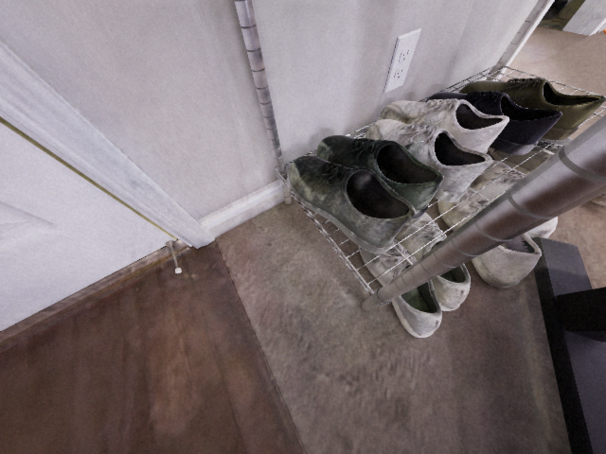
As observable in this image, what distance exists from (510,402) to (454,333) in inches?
4.95

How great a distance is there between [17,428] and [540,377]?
106.3cm

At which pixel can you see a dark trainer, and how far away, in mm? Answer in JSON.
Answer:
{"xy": [375, 221], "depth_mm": 305}

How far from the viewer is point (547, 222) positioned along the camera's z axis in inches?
17.42

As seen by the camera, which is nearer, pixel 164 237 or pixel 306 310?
pixel 306 310

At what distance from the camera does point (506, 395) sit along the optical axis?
35.4 cm

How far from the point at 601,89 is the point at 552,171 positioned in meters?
1.493

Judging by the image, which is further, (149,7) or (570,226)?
(570,226)

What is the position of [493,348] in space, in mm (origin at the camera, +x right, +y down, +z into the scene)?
(397, 253, 391)

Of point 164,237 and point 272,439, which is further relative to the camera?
point 164,237

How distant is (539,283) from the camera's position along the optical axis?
413 millimetres

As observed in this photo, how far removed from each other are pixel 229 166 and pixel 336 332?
45.9 cm

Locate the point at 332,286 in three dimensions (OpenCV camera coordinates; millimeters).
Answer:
(76, 151, 480)

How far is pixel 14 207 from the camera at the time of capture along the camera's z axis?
30.2 centimetres

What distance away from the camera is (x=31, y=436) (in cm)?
38.4

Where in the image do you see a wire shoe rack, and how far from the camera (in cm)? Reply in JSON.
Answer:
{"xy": [492, 228], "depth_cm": 11.0}

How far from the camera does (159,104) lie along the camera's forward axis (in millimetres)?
301

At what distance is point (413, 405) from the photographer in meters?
0.357

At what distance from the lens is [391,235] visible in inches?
12.24
